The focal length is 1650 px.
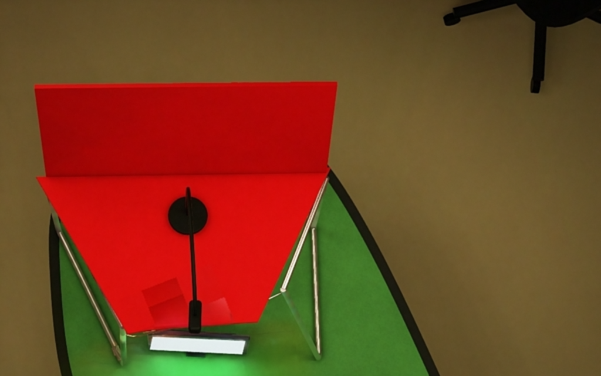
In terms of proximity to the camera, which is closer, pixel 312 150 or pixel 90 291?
pixel 312 150

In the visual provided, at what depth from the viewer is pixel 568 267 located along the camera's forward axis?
5.43m

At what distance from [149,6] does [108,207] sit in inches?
63.44

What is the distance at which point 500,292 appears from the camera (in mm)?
5387

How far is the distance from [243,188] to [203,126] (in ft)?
0.81

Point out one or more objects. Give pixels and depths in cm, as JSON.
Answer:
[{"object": "white light panel", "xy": [193, 349], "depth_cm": 446.3}, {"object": "red furniture", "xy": [159, 242], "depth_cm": 412.3}]

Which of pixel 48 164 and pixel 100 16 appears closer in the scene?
pixel 48 164

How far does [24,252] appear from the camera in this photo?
5.32 m

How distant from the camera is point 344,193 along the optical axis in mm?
4668

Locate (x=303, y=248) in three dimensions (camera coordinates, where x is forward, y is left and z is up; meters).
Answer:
(4.615, -0.009, -0.169)

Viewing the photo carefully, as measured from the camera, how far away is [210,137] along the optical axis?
4047 millimetres

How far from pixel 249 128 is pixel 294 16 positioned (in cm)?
167.1

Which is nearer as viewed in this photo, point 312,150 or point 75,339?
point 312,150

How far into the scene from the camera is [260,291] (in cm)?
410.3

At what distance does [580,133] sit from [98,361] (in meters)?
1.97

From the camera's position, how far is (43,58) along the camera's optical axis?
5.53 m

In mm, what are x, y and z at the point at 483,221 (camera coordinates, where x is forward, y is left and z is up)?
(5457, -608, -112)

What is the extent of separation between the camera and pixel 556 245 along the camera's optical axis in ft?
17.88
